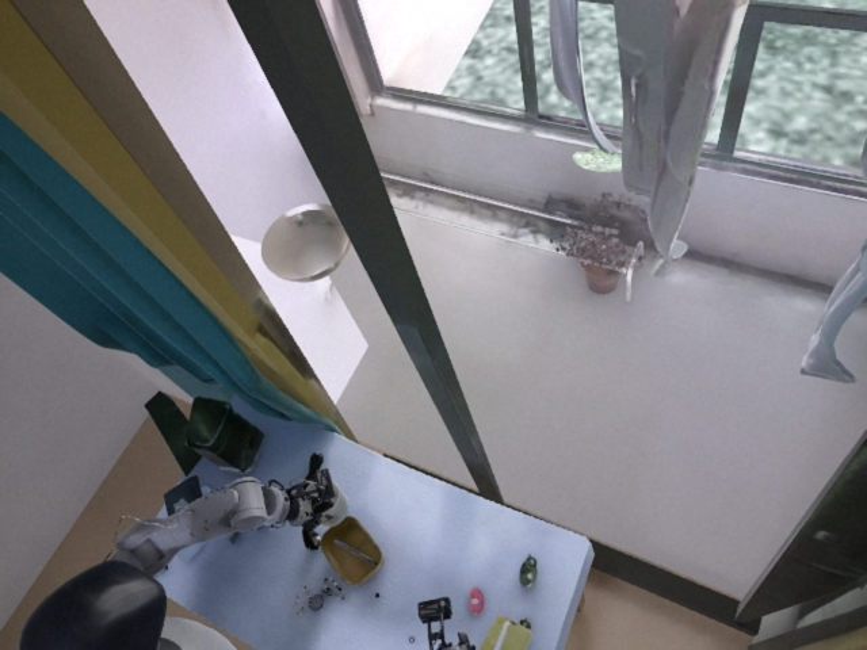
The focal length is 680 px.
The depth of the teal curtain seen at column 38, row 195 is 1.09 metres.
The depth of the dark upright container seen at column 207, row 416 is 1.87 metres.
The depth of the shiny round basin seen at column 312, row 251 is 2.60 metres.
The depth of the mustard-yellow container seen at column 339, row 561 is 1.82 metres.
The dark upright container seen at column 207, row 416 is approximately 0.15 metres in width.
